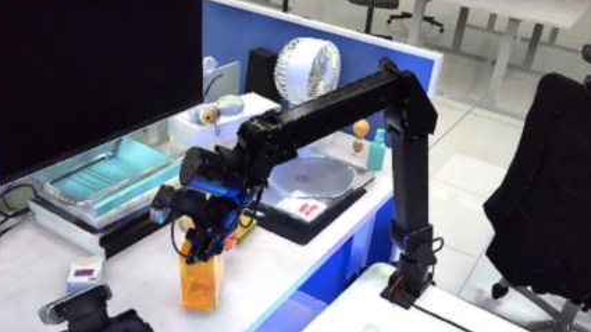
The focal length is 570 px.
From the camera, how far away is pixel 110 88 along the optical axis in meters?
1.116

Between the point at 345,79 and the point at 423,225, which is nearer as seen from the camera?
the point at 423,225

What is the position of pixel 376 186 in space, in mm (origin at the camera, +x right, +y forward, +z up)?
(210, 1467, -55)

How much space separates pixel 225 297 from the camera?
3.401 feet

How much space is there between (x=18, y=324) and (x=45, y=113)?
1.173ft

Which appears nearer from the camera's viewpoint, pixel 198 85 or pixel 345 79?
pixel 198 85

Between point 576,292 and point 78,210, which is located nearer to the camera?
point 78,210

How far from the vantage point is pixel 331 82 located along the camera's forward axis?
1.618 meters

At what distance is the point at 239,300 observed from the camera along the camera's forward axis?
40.68 inches

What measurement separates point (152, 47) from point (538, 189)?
1.132 m

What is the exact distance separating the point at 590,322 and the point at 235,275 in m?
1.746

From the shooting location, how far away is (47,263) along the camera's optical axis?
1079 mm

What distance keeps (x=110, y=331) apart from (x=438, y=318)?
24.35 inches

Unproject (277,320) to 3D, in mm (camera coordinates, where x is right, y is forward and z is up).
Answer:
(-66, 2049, -564)

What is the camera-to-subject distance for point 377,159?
1524mm

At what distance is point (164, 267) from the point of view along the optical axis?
3.605ft

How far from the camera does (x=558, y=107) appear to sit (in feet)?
4.990
